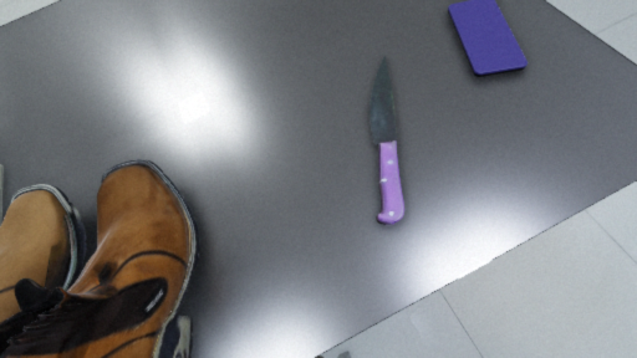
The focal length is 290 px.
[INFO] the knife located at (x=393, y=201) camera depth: 363 mm
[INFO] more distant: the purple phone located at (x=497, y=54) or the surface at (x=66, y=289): The purple phone located at (x=497, y=54)
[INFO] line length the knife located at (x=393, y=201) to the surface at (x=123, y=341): 308 mm
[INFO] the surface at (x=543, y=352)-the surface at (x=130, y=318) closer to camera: The surface at (x=130, y=318)
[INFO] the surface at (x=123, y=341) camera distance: 260 mm
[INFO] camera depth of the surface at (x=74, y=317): 219 mm
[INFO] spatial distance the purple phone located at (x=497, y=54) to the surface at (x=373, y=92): 189 mm
